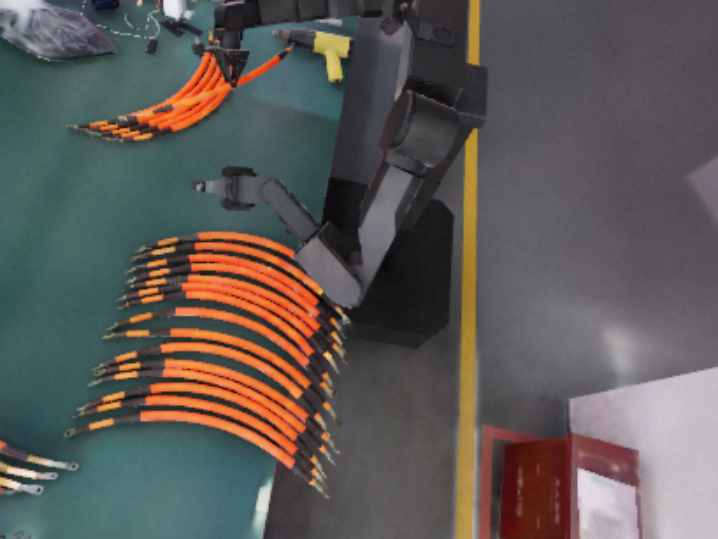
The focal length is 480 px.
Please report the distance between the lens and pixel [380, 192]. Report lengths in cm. 95.1 cm
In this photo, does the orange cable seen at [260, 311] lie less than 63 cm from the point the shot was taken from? nope
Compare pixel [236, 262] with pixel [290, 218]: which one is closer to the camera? pixel [290, 218]
